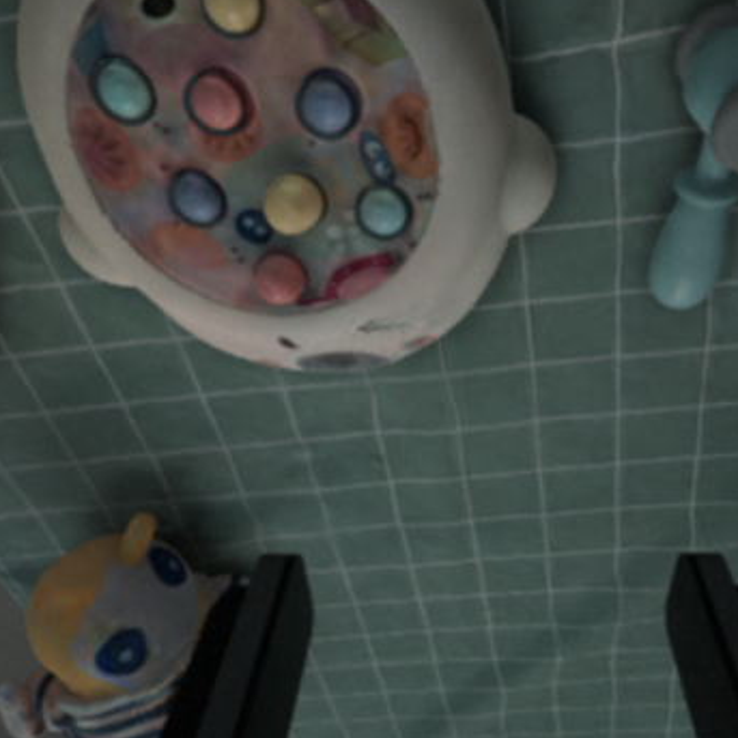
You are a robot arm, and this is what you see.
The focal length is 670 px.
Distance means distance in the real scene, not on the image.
Question: how far away is the point at [285, 648] from the point at [78, 74]
No need to be exact.
Answer: ~23 centimetres

Question: Camera-to-point at [450, 315] range? No need to be exact.
Answer: ~32 centimetres

Question: Find the depth of the point at [285, 648]. No need to be exact.
Answer: ~12 centimetres

Question: Camera-to-point at [117, 3] range? No need to be exact.
Answer: ~25 centimetres

Question: Estimate the distance from the camera to the point at [104, 37]. No need to be exact.
Answer: ~26 centimetres

Question: Where along the depth axis is the point at [480, 9], counting from the camera? No need to be exact.
Answer: ~25 centimetres

